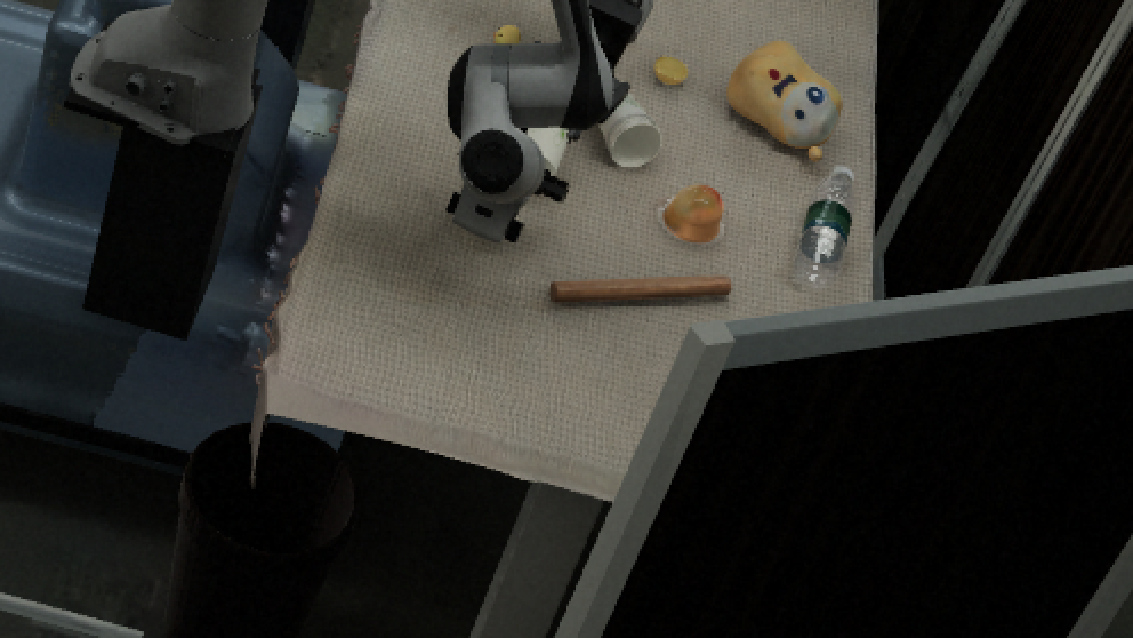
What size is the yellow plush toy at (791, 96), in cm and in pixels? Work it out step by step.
Physical span ≈ 15.6 cm
Edge pixels: (740, 61), (835, 127)
Apparent span = √((835 - 740)² + (127 - 61)²) = 116 px
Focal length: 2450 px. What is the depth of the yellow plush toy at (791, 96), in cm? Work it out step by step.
Depth = focal length × physical span / apparent span = 2450 × 15.6 / 116 = 329.5 cm
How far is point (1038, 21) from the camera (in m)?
3.807
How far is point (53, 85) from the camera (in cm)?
321.3
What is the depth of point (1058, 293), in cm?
159.3
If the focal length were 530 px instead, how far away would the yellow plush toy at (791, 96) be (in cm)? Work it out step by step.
Depth = focal length × physical span / apparent span = 530 × 15.6 / 116 = 71.3 cm
